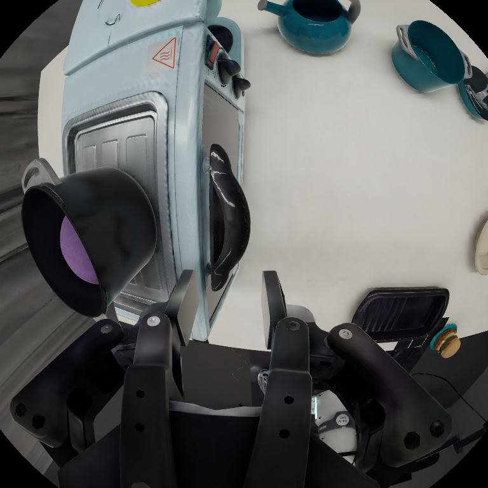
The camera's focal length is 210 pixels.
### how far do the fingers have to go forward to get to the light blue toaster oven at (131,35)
7.1cm

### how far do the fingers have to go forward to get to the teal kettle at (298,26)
18.8cm

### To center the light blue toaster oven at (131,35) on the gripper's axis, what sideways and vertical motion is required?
Left 9.1cm / up 19.2cm

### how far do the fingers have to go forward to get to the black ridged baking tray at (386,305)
18.8cm

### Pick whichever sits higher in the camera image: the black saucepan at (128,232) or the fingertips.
The black saucepan at (128,232)

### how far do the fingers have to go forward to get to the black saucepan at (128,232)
3.0cm

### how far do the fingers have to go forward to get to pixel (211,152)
7.1cm

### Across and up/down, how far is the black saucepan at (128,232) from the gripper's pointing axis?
Left 7.4cm / up 2.0cm

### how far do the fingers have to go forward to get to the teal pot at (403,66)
17.9cm

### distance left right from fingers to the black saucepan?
Left 7.4cm

